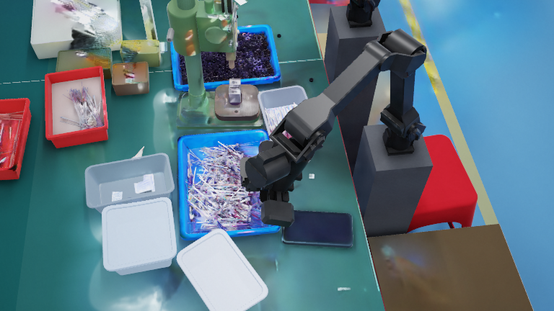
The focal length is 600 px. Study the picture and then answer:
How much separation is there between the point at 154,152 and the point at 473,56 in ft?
6.052

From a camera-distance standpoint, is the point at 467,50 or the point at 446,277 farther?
the point at 467,50

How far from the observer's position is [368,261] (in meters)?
1.283

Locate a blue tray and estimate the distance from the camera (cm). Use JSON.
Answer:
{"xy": [184, 234], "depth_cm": 126.5}

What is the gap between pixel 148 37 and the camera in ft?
5.244

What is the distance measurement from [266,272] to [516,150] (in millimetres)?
1571

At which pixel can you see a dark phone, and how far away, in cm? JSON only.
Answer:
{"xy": [314, 232], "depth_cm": 130.8}

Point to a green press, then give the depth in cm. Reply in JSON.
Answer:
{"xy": [186, 18], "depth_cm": 123.7}

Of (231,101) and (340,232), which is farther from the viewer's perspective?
(231,101)

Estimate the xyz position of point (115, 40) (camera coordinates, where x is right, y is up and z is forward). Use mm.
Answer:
(-435, 309, 1614)

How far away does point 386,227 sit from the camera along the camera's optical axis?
1661 millimetres

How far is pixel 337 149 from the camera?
146.1 centimetres

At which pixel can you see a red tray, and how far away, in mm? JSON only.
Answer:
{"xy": [24, 104], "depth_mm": 1468}

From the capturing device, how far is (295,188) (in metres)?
1.391

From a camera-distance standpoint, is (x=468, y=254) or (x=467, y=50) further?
(x=467, y=50)

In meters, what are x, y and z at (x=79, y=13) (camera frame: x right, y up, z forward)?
(-0.541, 0.391, 1.648)

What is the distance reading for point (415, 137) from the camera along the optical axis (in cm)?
139.0

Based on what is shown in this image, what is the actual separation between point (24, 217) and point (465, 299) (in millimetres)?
1096

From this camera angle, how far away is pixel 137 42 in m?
1.592

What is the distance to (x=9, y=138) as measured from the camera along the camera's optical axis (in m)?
1.453

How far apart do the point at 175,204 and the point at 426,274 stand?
70.1 cm
